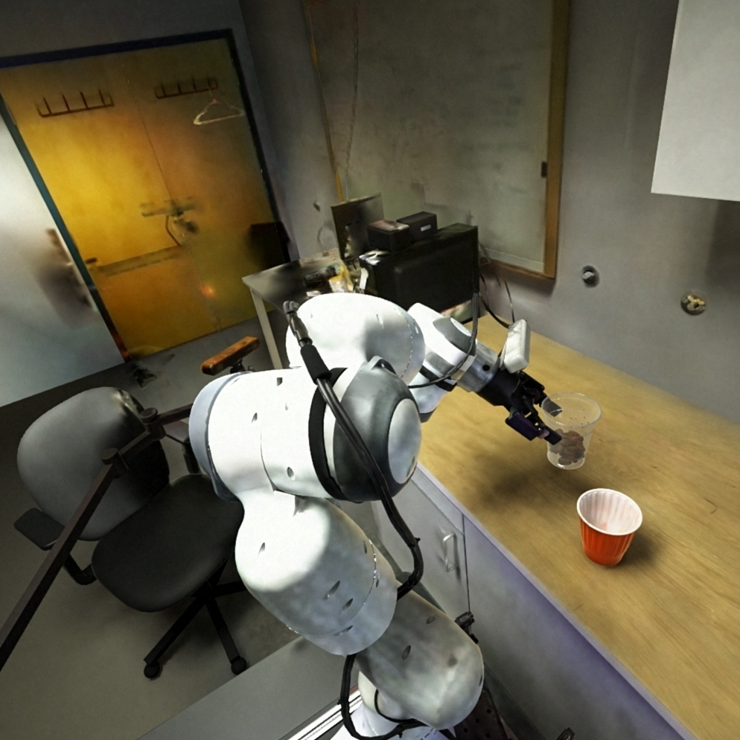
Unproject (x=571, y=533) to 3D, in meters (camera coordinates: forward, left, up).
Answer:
(0.894, -0.386, -0.314)

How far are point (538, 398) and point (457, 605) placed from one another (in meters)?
0.785

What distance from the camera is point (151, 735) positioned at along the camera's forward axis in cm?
85.3

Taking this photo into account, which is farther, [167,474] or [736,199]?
[167,474]

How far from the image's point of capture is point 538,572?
837mm

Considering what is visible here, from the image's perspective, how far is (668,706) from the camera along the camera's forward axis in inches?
25.26

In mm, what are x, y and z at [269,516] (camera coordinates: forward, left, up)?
(380, 82, -120)

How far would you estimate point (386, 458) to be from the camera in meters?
0.338

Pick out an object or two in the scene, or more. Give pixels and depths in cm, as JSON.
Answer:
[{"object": "transparent cup", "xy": [576, 438], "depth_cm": 81.8}, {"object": "orange cup", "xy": [601, 533], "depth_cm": 77.0}]

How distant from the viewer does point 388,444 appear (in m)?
0.341

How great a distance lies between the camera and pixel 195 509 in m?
1.648

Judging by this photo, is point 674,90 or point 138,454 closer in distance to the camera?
point 674,90

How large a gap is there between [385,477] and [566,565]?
0.663 meters

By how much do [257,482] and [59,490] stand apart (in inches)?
57.96

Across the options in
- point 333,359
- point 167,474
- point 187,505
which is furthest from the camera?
point 167,474

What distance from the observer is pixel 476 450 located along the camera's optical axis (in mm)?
1127

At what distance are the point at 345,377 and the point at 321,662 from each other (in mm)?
795

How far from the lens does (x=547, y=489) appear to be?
3.256 ft
